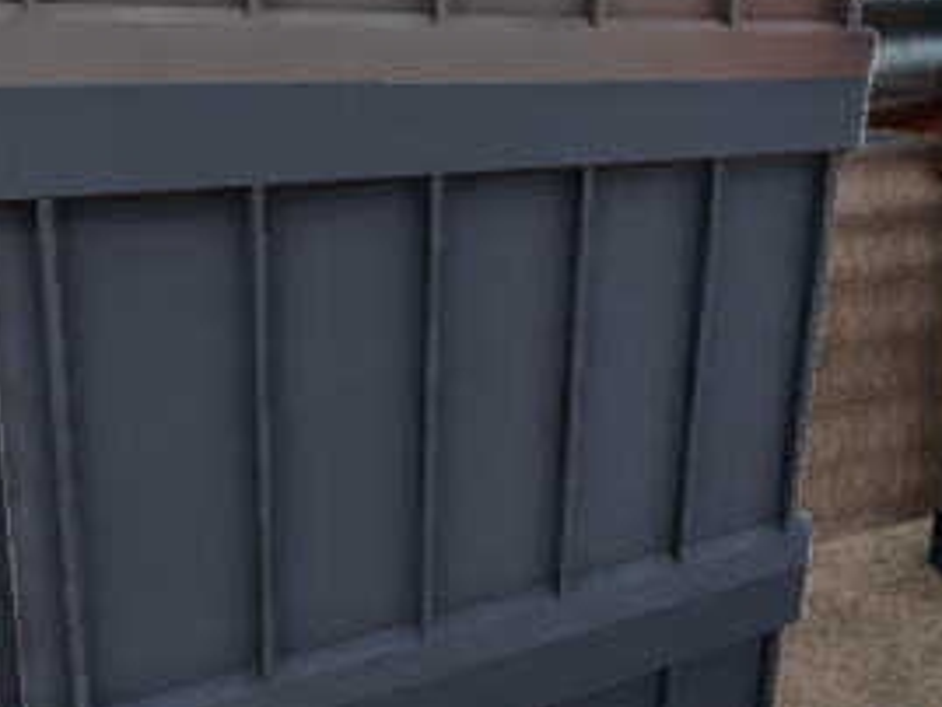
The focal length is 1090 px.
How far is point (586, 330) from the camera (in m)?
0.527
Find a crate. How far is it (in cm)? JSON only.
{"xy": [271, 369], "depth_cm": 45.0}
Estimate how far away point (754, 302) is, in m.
0.578
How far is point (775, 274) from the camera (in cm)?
58.0
